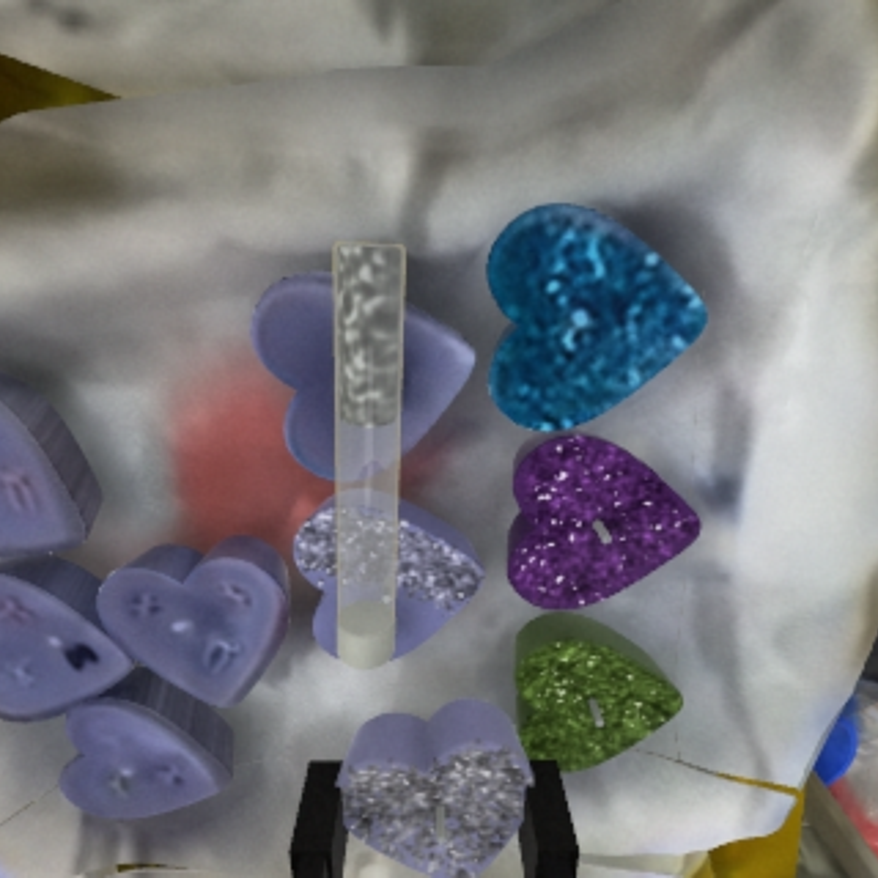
- the purple glitter heart candle seen at (580, 550) lateral offset relative to the gripper: 29mm to the right
- the purple glitter heart candle seen at (580, 550) distance along gripper axis: 17mm
- nearest to gripper (the green glitter heart candle seen at (566, 657) | the blue glitter heart candle seen at (602, 349)): the green glitter heart candle
